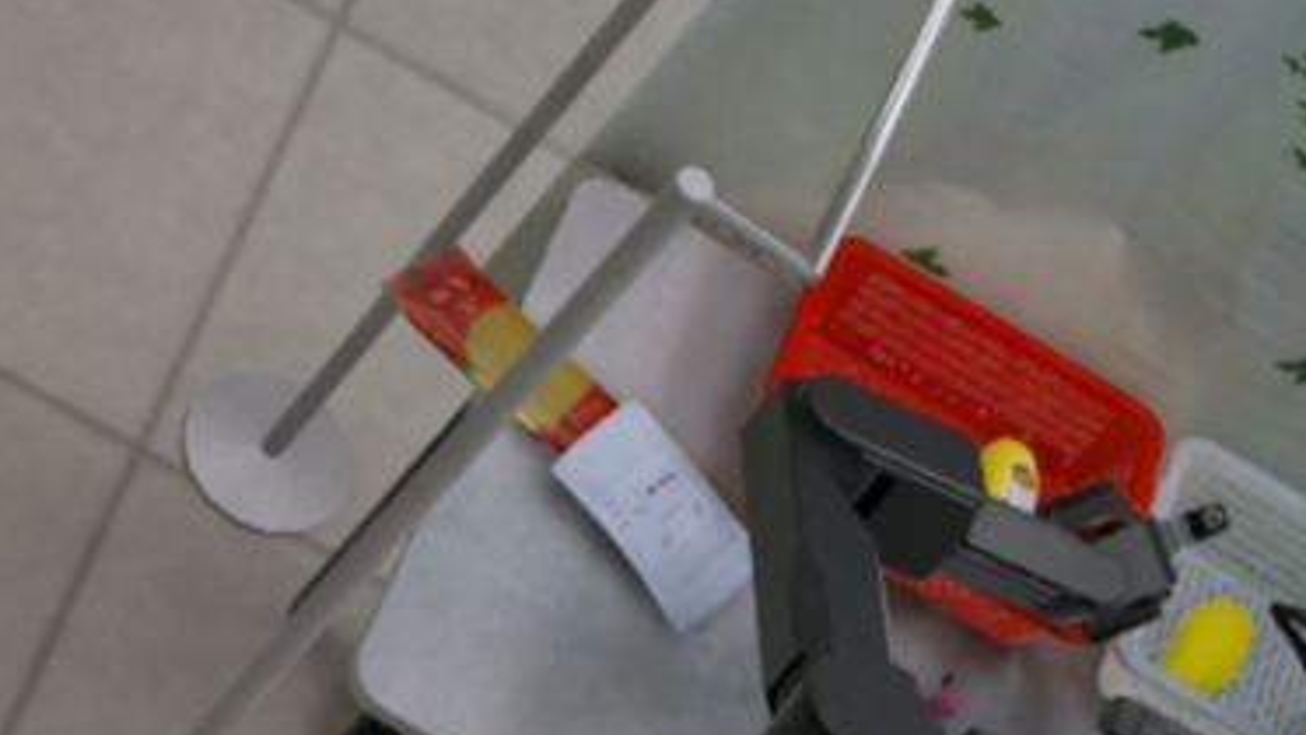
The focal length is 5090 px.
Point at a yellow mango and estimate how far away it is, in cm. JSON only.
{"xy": [1227, 635], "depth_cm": 443.0}
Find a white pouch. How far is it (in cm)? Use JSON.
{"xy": [631, 456], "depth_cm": 426.7}
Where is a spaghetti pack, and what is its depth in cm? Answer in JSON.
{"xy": [446, 306], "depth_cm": 425.6}
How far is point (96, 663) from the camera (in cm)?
484.6
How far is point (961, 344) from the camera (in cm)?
442.5
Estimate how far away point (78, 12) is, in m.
5.195
